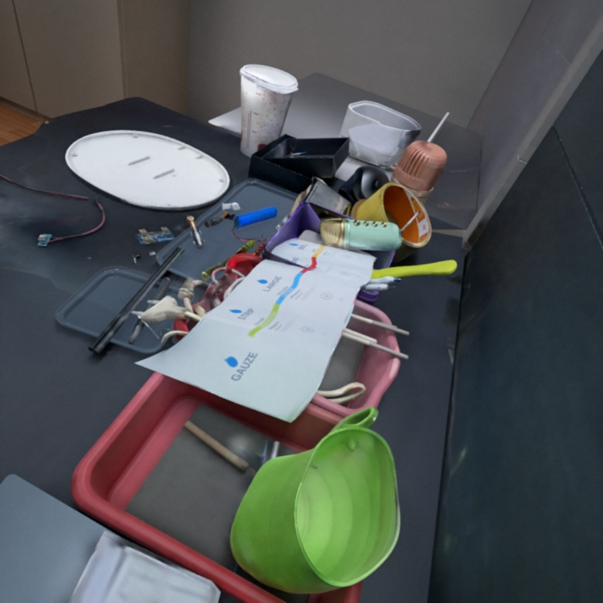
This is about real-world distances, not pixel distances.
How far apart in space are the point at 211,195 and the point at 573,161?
0.43 meters

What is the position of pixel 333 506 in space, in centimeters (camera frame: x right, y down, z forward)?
(2.2, 14.0, 26.6)

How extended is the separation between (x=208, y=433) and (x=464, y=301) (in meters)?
0.37

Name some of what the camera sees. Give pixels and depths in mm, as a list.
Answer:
- green plastic cup (307, 524): 267 mm
- white printed leaflet (295, 331): 304 mm
- white oval plate (183, 177): 570 mm
- thin black rod (150, 282): 389 mm

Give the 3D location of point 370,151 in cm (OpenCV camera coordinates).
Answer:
(13.0, -28.4, 73.8)

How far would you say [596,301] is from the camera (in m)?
0.24

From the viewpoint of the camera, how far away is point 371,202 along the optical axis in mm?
512

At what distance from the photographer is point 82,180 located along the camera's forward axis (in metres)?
0.50

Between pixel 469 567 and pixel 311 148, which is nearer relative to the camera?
pixel 469 567

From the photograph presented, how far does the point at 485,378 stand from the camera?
34.3 cm

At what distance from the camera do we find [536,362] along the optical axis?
0.895ft

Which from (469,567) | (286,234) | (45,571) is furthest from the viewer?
(286,234)

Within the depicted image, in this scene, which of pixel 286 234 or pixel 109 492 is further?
pixel 286 234

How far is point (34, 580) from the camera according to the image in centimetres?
18.2

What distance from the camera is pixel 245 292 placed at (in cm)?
35.0

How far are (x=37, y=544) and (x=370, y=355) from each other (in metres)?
0.28

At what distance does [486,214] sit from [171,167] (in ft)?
1.55

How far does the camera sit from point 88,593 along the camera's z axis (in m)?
0.18
